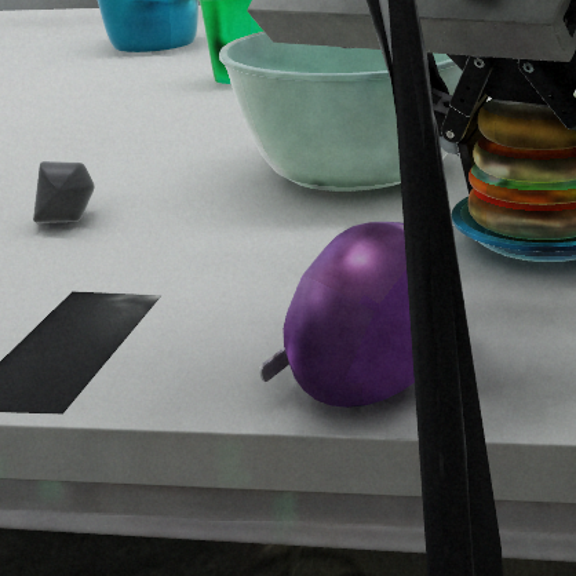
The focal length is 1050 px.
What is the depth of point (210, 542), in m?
1.56
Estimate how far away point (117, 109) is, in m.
0.84
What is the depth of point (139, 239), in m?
0.57
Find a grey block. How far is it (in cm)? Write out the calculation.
Position in the image: (55, 185)
Edge pixels: (62, 221), (67, 162)
Span in pixels = sqrt((67 - 62)**2 + (221 - 162)**2) = 59 px
Physical span ~ 3.3 cm
Distance from the camera = focal length * physical span / span in pixels = 1050 * 3.3 / 59 = 58.7 cm
